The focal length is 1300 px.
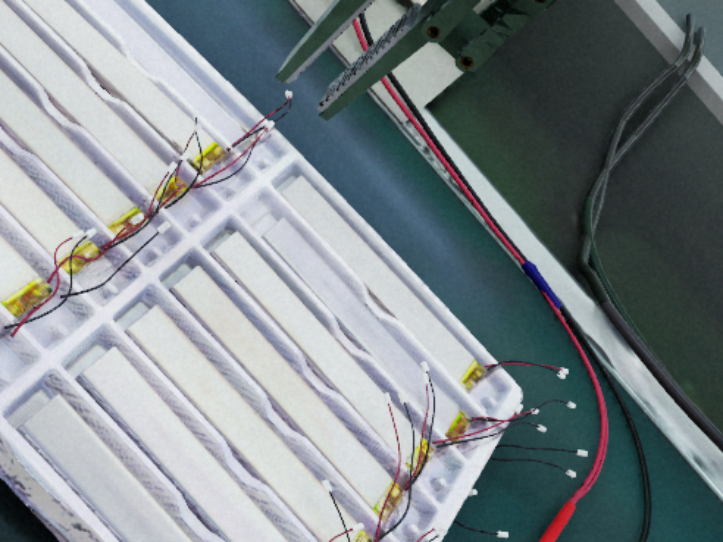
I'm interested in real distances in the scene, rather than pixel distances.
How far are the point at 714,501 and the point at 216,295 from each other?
357 millimetres

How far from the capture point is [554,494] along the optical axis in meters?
0.649

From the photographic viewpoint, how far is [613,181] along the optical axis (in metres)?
0.929

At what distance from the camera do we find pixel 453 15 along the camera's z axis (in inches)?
21.96

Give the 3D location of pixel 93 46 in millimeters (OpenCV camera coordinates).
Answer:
(-120, -101, 576)

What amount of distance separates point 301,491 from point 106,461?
0.087 metres

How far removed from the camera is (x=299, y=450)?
1.690 ft

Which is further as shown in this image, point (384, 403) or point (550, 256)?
point (550, 256)

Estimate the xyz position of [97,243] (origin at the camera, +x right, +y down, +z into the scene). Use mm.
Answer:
(-104, -11, 509)

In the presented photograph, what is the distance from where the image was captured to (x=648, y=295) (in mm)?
866

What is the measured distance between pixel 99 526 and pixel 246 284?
0.146m

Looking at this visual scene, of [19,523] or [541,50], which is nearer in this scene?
[19,523]

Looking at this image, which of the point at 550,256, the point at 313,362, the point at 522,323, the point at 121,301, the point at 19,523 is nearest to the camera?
the point at 19,523

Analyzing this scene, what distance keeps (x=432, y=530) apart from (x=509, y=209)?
297mm

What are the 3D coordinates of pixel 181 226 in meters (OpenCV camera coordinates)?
(-0.075, -0.018, 0.537)

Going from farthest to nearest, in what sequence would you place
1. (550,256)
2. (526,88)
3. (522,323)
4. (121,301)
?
(526,88), (550,256), (522,323), (121,301)

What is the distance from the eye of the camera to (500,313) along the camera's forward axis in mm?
708

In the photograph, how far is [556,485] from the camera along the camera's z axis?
654 millimetres

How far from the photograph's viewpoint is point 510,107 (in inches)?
34.93

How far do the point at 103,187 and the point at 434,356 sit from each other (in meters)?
0.175

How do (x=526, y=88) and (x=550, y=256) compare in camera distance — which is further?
(x=526, y=88)

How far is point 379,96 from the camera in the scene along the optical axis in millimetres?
747

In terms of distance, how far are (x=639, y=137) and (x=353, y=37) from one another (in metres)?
0.309
